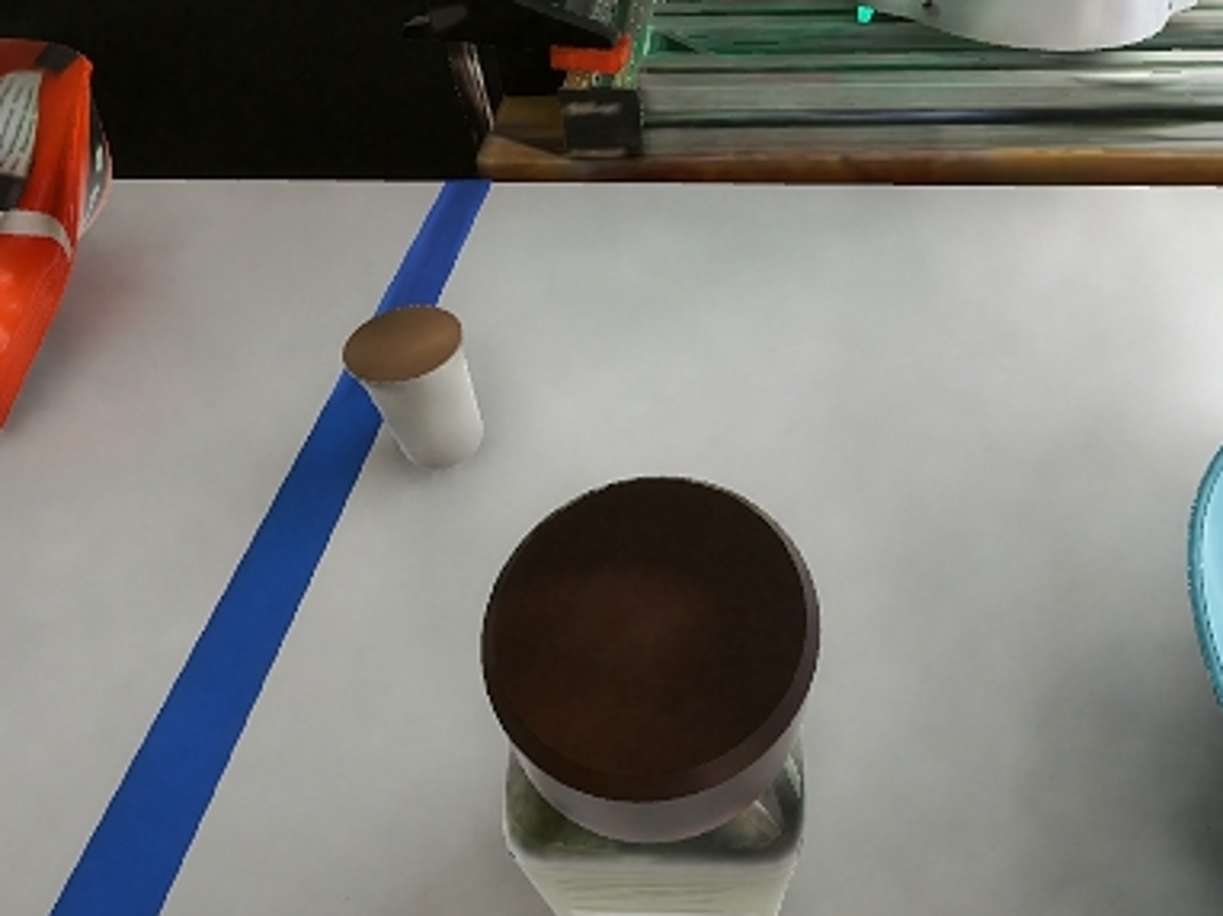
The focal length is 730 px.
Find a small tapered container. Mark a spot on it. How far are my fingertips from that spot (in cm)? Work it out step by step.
Where the fingertips would meet: at (681, 902), depth ~ 10.1 cm
Small tapered container: at (414, 363), depth ~ 21.1 cm
Forward = object depth - fingertip depth = 21.1 - 10.1 = 11.0 cm
Right of the fingertips ~ -8.3 cm
Down from the fingertips ~ -7.4 cm
Distance = sqrt(forward**2 + right**2 + down**2) = sqrt(11.0**2 + (-8.3)**2 + (-7.4)**2) = 15.6 cm
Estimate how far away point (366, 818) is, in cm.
17.1
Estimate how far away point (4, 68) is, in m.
0.266
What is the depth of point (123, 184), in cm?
36.9
